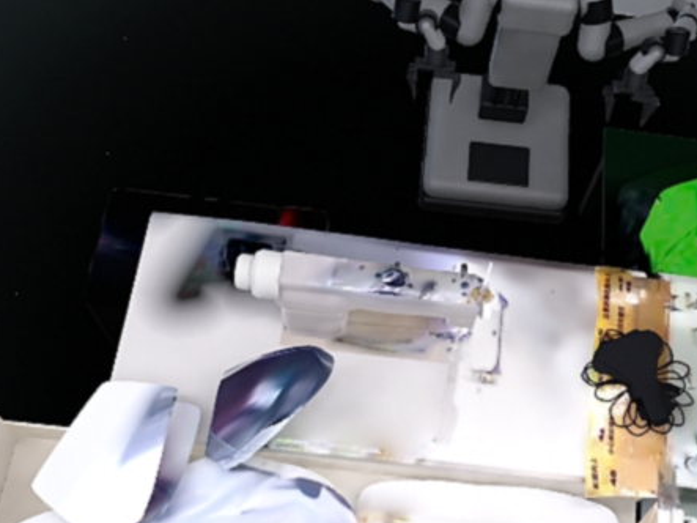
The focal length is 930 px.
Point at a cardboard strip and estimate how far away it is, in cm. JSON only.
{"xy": [617, 470], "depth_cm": 209.8}
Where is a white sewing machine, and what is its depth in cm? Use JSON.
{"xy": [389, 323], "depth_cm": 218.0}
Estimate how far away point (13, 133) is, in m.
3.092
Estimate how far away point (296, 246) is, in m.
2.232
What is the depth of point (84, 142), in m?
3.109
